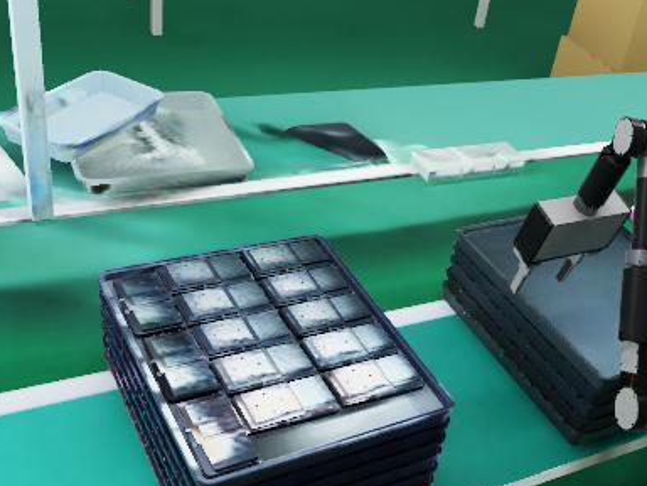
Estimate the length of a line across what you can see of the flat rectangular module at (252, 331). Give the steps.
True size ≈ 11.6 cm
Opposite edges: (198, 344), (284, 325)
Size in pixels = sqrt((284 - 198)^2 + (344 - 325)^2) = 88 px
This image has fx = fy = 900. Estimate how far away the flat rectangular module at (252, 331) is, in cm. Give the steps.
Distance from the camera = focal length * true size / size in pixels = 900 * 11.6 / 88 = 118.6 cm
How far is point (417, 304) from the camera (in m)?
1.613
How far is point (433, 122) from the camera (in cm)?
218.5
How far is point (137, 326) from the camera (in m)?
1.166
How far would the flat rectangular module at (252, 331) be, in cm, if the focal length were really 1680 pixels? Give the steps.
Distance from the camera = focal length * true size / size in pixels = 1680 * 11.6 / 88 = 221.5 cm
